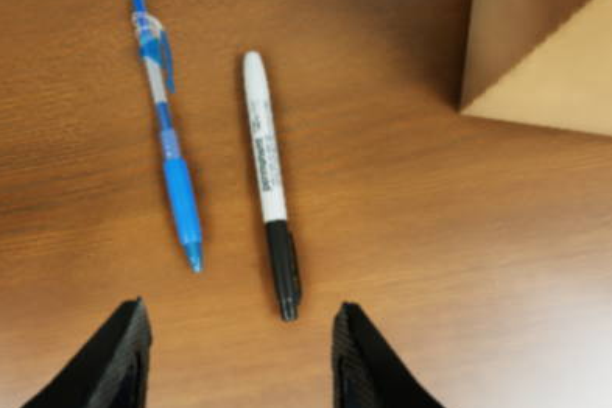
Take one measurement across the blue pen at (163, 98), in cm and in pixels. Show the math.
True size ≈ 14.2 cm
Edges: (144, 1), (198, 272)
Apparent size = sqrt((198 - 144)^2 + (272 - 1)^2) = 276 px
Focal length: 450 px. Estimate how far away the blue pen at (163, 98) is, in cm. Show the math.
Depth = focal length * true size / apparent size = 450 * 14.2 / 276 = 23.2 cm
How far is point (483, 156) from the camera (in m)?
0.23
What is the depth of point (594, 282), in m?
0.23
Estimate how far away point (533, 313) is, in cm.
22.4
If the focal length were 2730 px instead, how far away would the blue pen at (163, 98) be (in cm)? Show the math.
Depth = focal length * true size / apparent size = 2730 * 14.2 / 276 = 140.5 cm
